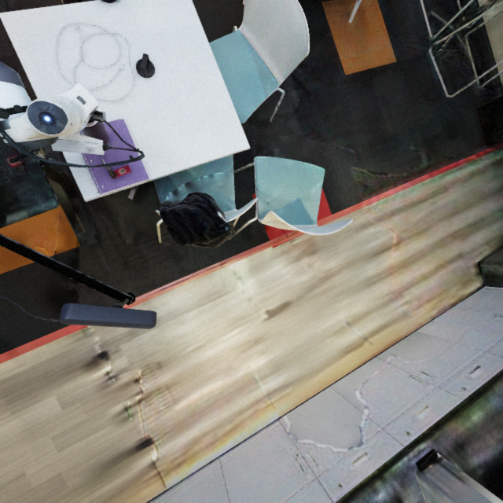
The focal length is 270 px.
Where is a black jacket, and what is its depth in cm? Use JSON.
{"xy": [191, 222], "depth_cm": 98.8}
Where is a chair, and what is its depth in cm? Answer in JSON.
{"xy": [295, 189], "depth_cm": 163.0}
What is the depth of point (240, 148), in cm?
126.0
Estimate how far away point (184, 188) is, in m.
1.444
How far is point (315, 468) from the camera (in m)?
1.479
